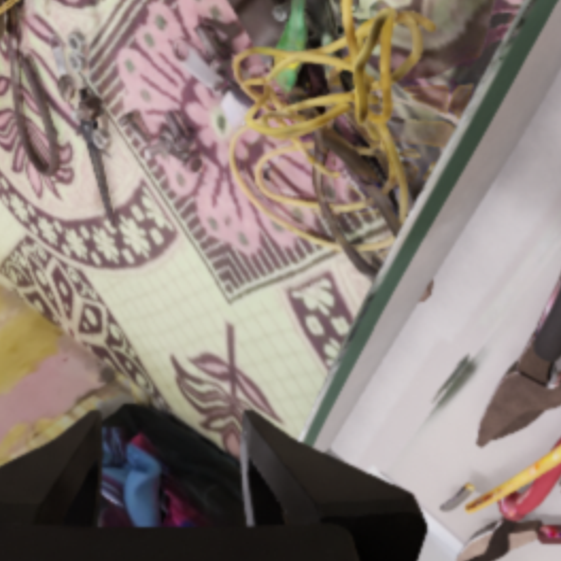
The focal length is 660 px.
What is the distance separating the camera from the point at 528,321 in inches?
10.25

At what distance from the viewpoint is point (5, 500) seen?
96mm

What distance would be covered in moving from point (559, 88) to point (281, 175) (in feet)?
0.494

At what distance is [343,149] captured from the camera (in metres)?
0.270

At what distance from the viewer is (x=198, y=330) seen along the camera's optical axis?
454 mm

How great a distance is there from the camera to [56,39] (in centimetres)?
38.2

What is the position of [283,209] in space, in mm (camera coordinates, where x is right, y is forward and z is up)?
(2, 332, 36)

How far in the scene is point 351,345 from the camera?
0.890ft

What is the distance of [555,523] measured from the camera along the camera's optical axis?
30.0cm

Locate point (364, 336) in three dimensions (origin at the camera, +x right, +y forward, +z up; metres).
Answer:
(0.036, 0.275, -0.023)

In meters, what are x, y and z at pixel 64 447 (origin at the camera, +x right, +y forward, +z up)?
(-0.045, 0.130, -0.035)

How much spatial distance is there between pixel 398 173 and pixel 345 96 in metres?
0.039

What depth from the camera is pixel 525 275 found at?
0.251 meters

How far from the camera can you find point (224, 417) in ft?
1.627
